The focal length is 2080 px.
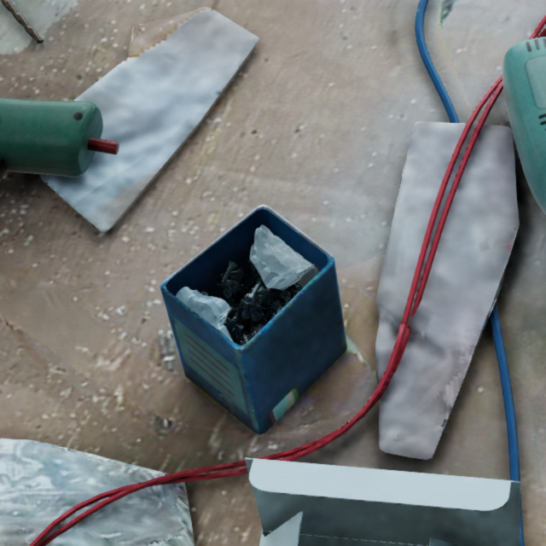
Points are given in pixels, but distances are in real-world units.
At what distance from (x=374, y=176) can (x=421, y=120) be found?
0.049m

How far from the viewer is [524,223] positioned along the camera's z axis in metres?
1.209

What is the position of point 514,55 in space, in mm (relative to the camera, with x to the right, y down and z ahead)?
(140, -126, 1210)

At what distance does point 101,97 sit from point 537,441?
0.354 m

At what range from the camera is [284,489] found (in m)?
0.942

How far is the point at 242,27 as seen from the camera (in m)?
1.303

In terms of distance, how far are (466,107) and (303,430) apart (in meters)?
0.238

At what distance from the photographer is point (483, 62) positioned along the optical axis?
127.6cm

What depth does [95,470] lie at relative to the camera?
1134 millimetres

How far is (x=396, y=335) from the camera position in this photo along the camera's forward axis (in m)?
1.168

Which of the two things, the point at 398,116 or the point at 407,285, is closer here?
the point at 407,285

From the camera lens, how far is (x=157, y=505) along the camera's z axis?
1126mm

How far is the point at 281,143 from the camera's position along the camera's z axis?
1258 millimetres

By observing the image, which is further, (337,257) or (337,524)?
(337,257)

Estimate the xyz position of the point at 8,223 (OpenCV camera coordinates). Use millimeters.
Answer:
(-158, -30, 1246)

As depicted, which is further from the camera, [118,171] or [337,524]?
[118,171]

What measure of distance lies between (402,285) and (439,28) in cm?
19.6

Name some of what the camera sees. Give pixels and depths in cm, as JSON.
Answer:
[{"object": "blue cord", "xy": [503, 371], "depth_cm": 115.0}, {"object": "light grey strip", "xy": [177, 48], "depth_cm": 129.9}, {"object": "green drill", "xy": [43, 135], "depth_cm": 122.4}, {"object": "red cord", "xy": [399, 348], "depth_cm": 115.6}]
